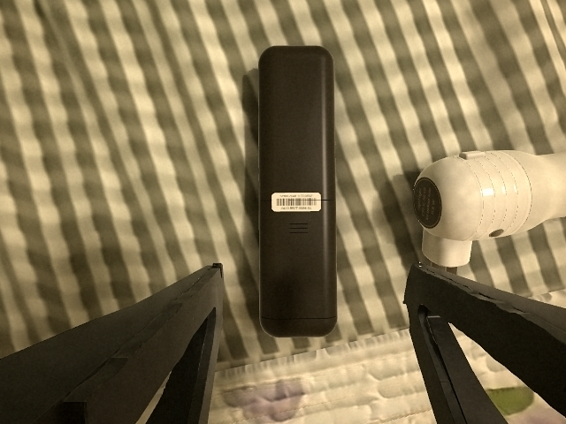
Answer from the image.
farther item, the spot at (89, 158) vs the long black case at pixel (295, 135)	The spot at (89, 158)
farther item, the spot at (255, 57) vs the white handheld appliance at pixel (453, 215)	The spot at (255, 57)
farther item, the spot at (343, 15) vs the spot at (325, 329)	The spot at (343, 15)
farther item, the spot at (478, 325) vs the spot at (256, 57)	The spot at (256, 57)
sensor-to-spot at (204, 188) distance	19 centimeters
